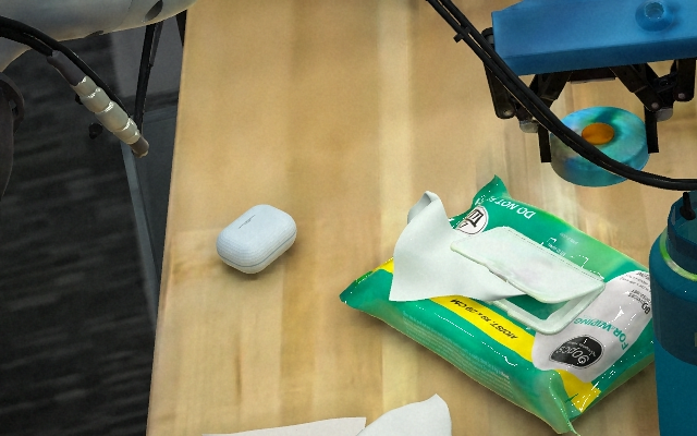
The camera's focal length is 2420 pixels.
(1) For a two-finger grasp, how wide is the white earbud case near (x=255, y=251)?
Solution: 0.2 ft, roughly.
